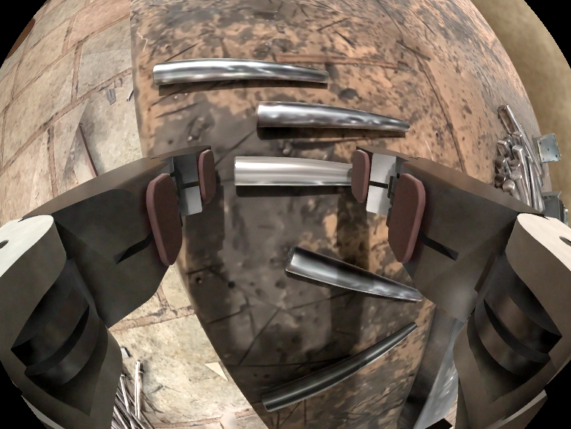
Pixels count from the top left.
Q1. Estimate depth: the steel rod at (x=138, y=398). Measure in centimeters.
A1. 76.9cm

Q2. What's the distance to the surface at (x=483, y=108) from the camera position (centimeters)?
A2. 23.4cm

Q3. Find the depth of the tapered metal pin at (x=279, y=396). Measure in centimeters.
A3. 15.0cm

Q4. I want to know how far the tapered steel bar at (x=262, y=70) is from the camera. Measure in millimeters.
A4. 157mm

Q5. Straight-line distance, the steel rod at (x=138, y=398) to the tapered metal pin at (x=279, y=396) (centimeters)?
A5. 140.7cm

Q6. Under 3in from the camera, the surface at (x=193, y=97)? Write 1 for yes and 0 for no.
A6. 0

